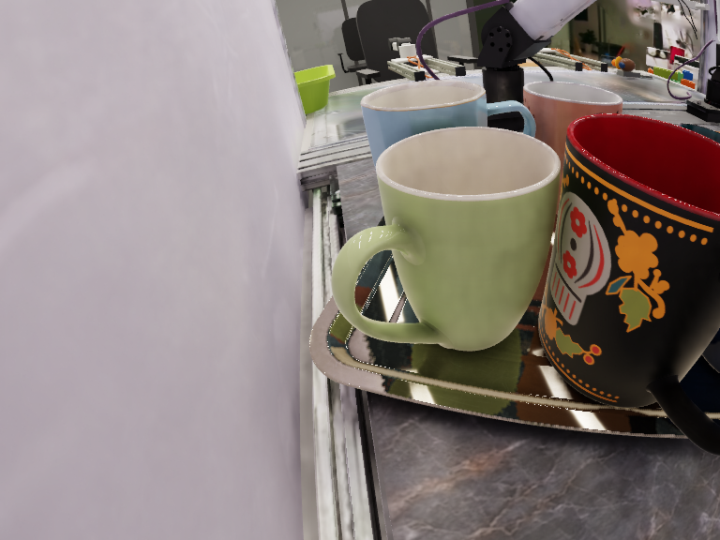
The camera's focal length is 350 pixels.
> Depth reading at the spot at pixel <564, 517>?
A: 5.2 cm B: 41.2 cm C: 10.4 cm D: 20.6 cm
C
> If I'm looking through this camera, how far away is the spot at pixel <202, 40>?
A: 6.5 cm B: 10.6 cm C: 17.2 cm
C
> Is the black floral mug seen at <650, 210> or is the spot at pixel <269, 110> the farther one from the camera?
A: the black floral mug seen at <650, 210> B: the spot at pixel <269, 110>
B
> the spot at pixel <224, 334> further from lens than the light green cup seen at <439, 191>
A: No B: Yes
A
